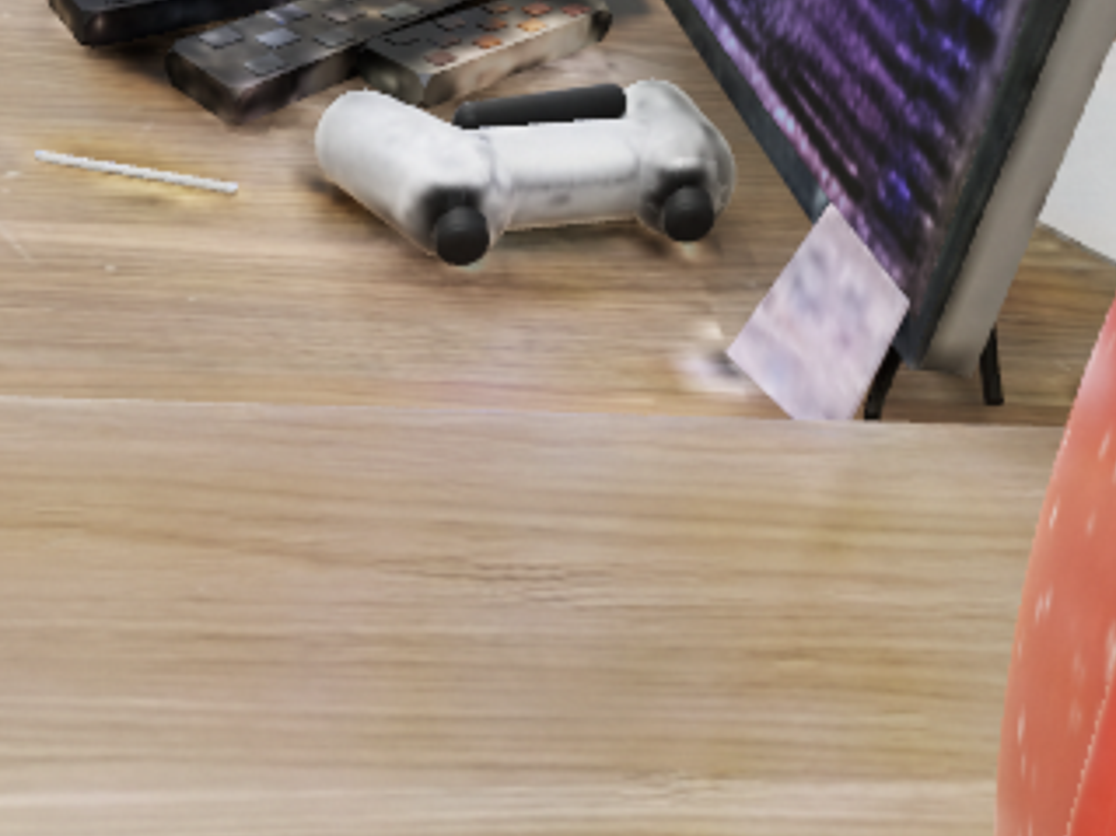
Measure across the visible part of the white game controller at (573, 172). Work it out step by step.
Actual span ≈ 15.4 cm
Opposite edges: (332, 181), (734, 166)
Span in the image = √((734 − 332)² + (181 − 166)²) = 402 px
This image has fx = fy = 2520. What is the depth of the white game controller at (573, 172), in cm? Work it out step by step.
Depth = focal length × actual span / span in the image = 2520 × 15.4 / 402 = 96.5 cm
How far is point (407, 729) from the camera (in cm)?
63.9
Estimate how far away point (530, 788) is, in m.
0.63
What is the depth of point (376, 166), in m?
0.94
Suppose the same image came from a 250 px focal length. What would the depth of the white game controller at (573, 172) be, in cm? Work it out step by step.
Depth = focal length × actual span / span in the image = 250 × 15.4 / 402 = 9.6 cm
